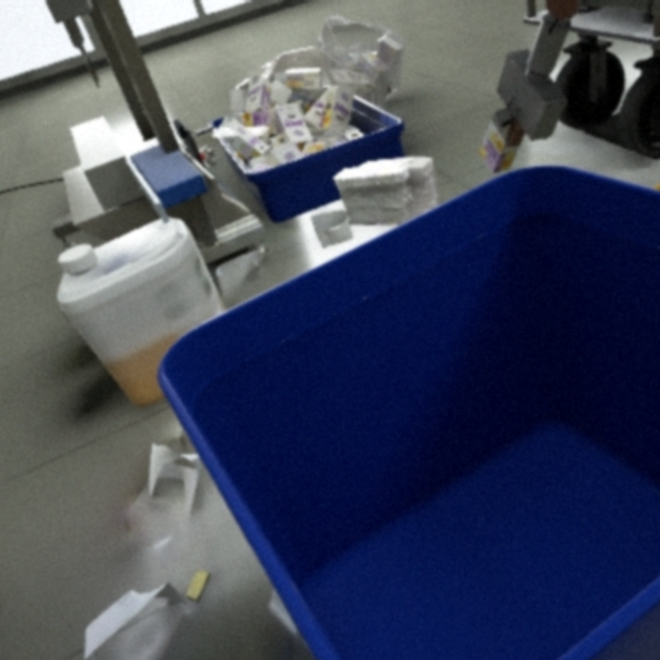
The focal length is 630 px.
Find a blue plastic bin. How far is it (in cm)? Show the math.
Location: (297, 179)
Edges: (242, 182), (402, 132)
Apparent span = √((402 − 242)² + (182 − 132)²) = 168 px
Actual span ≈ 45.3 cm
Depth = focal length × actual span / apparent span = 630 × 45.3 / 168 = 169.9 cm
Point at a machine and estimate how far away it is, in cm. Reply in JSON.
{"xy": [117, 195], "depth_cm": 134.7}
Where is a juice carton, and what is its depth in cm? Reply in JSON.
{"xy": [296, 129], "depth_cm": 179.3}
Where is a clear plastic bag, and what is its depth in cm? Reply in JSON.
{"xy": [355, 38], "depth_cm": 216.3}
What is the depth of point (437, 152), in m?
1.758
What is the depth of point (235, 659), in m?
0.710
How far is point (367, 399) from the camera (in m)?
0.681
